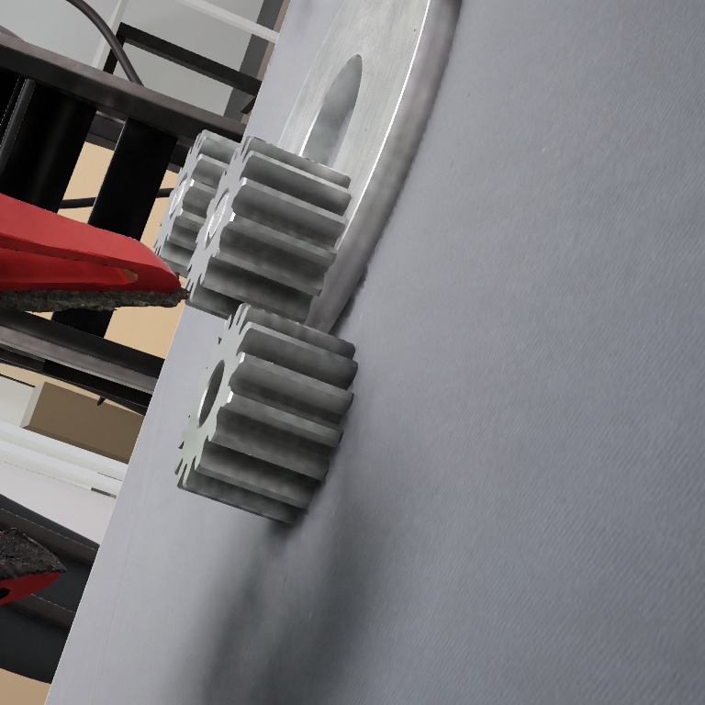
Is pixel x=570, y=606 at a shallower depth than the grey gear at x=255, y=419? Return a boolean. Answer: True
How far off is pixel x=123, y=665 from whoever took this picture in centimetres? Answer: 44.8 centimeters
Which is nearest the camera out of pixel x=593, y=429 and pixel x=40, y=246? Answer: Pixel x=593, y=429
